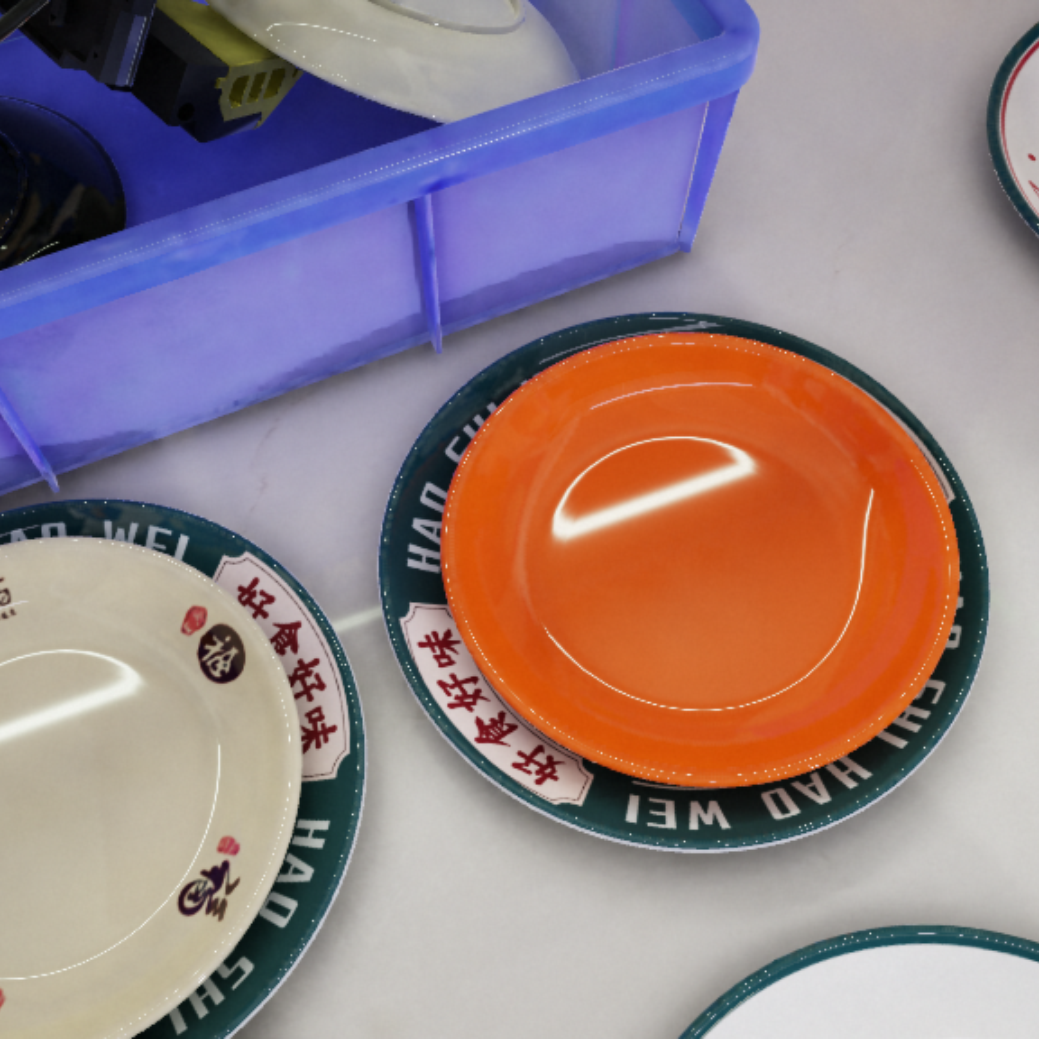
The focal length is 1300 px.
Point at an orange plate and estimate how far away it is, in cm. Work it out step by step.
Pixel: (783, 590)
Endpoints: (468, 444), (930, 675)
Size in pixels = √((930 − 468)² + (675 − 444)²) = 517 px
Physical size ≈ 15.1 cm
Depth = focal length × physical size ÷ size in pixels = 1300 × 15.1 ÷ 517 = 38.0 cm
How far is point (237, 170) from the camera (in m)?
0.495
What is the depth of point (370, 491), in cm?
42.9
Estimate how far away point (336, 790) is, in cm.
36.0
